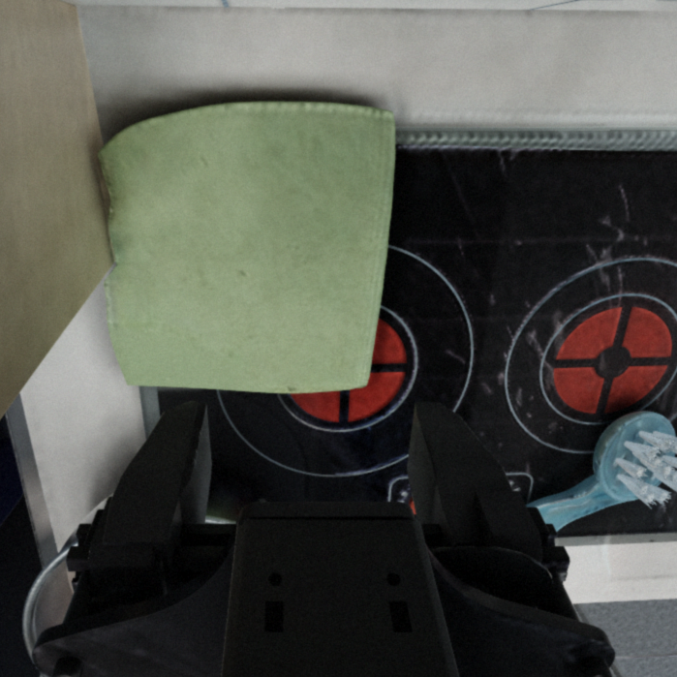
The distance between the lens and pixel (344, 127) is 202mm.
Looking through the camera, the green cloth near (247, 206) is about 207mm away.
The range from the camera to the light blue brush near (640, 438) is 263mm.
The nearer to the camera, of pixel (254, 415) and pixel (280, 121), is pixel (280, 121).
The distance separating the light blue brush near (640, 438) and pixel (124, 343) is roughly 216mm.
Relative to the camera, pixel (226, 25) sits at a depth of 194mm.
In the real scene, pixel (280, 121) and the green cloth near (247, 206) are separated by 30mm, point to point.
